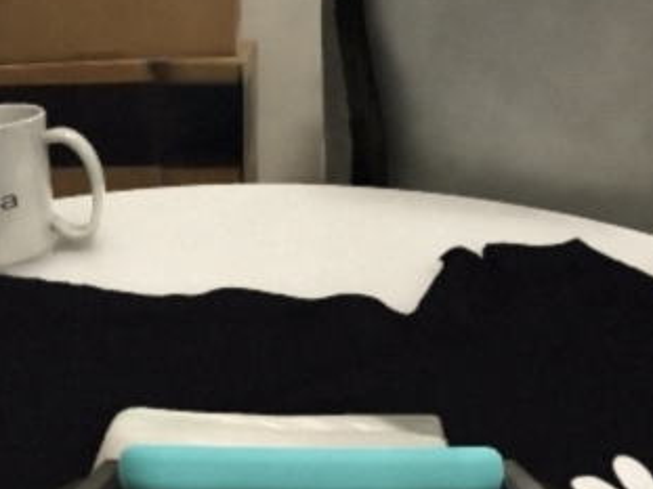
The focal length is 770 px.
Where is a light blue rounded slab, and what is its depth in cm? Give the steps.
Pixel: (410, 473)
Opposite edges: (120, 473), (503, 476)
Apparent size = sqrt((503 - 120)**2 + (476 - 473)**2) = 383 px
True size ~ 6.7 cm
Depth = focal length * true size / apparent size = 770 * 6.7 / 383 = 13.5 cm
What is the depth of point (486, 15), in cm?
58.9
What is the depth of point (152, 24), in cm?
126.3
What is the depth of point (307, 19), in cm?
159.4
